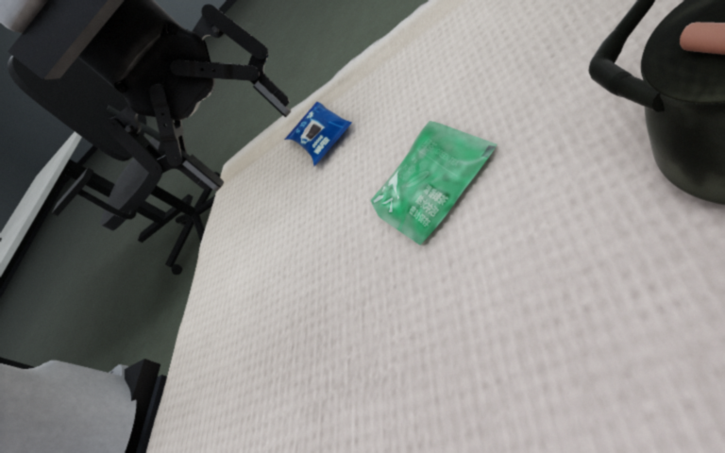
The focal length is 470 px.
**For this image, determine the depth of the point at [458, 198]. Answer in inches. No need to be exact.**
14

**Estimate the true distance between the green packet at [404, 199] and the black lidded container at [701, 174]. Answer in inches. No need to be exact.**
8

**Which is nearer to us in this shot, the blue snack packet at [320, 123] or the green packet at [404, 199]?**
green packet

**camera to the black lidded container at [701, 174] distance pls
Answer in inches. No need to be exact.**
8

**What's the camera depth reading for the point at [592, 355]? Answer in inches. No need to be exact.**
9

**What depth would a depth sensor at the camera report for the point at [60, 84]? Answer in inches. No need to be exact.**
75

